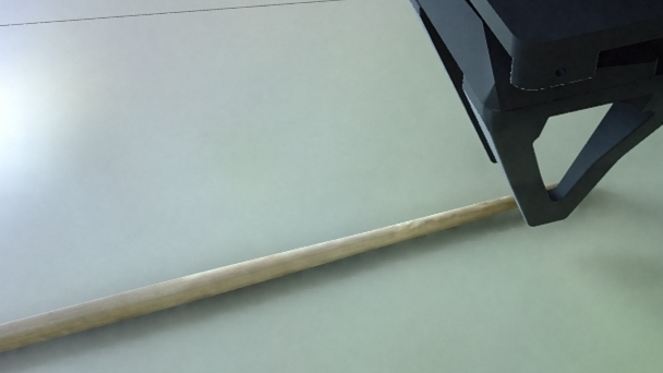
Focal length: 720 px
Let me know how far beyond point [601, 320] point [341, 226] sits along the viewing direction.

4.5 centimetres

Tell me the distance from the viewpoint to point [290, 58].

36.8 centimetres

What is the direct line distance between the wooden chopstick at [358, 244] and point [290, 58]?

13.8 centimetres

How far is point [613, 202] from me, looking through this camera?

27.1 centimetres

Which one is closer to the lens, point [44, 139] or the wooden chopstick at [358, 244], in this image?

the wooden chopstick at [358, 244]

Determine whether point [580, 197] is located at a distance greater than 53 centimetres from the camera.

no

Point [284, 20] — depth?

39.5 centimetres

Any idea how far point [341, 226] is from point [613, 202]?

10.3 centimetres

